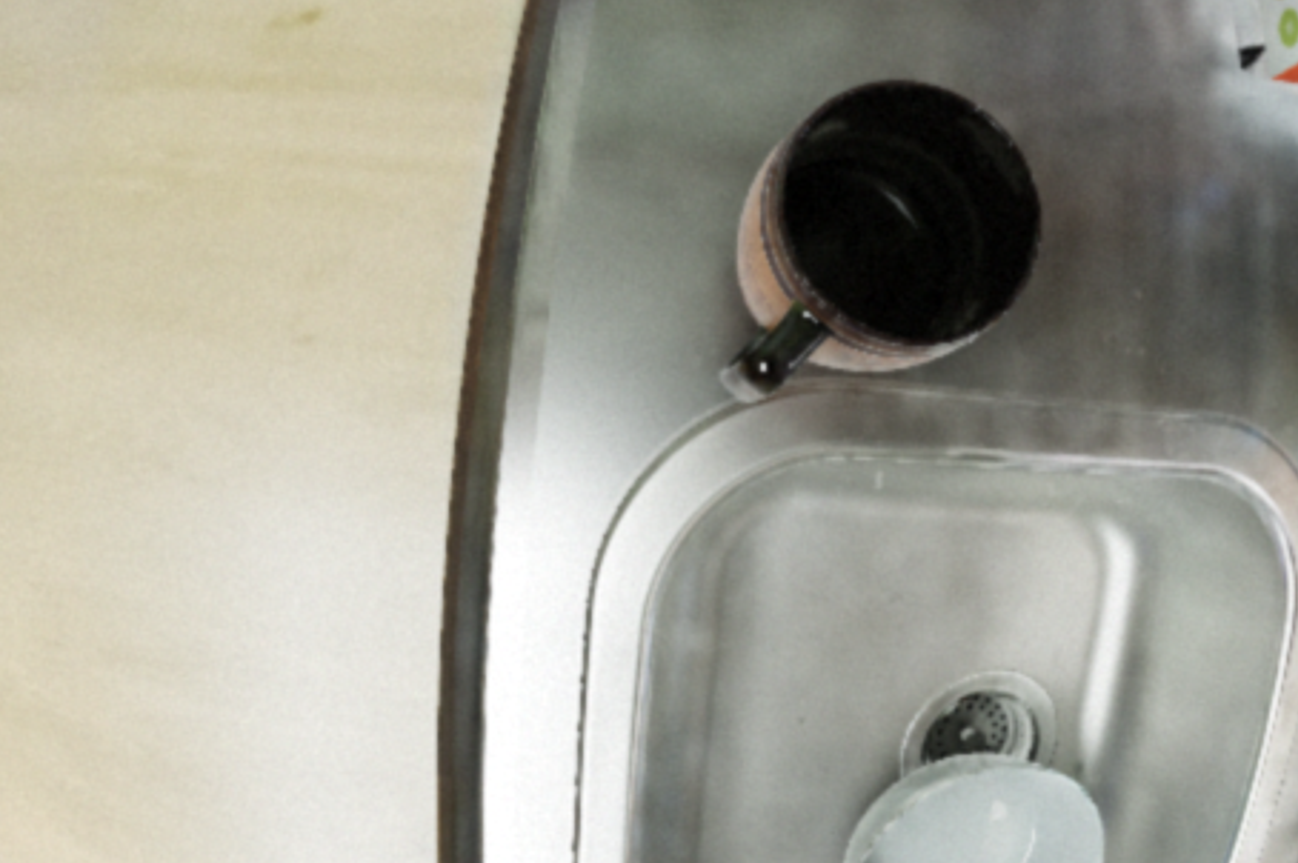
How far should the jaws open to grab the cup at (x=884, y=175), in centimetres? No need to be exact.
~10 cm
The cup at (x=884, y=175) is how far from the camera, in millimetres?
~331 mm
